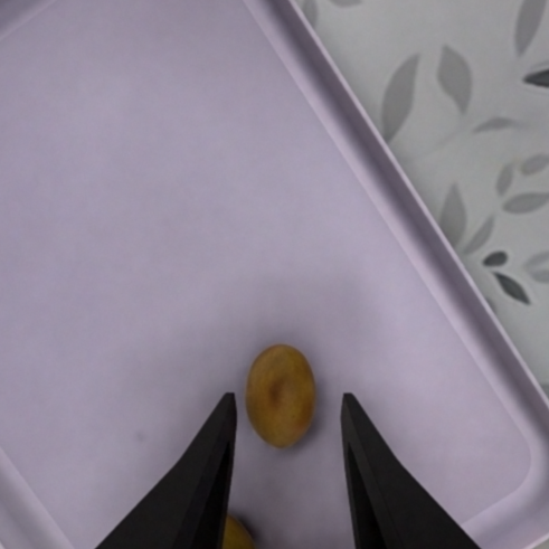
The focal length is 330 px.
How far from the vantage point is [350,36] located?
0.141 meters

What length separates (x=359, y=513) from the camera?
0.092 metres

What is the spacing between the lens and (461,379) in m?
0.138

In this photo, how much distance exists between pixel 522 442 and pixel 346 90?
16.4cm

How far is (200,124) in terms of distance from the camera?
0.141 metres

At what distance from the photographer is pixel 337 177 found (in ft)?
0.455

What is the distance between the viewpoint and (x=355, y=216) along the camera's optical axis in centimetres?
13.9

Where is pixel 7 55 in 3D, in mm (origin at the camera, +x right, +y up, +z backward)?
(-109, 89, -144)

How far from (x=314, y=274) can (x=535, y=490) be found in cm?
13.5

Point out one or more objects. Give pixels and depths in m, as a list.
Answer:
- olive (271, 395): 0.115 m

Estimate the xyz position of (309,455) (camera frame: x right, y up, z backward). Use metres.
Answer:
(0.015, -0.079, -0.141)

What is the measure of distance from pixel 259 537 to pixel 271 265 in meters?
0.120

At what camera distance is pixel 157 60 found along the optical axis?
14.2 cm

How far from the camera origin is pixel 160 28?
0.141 meters

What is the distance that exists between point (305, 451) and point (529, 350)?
0.108 meters
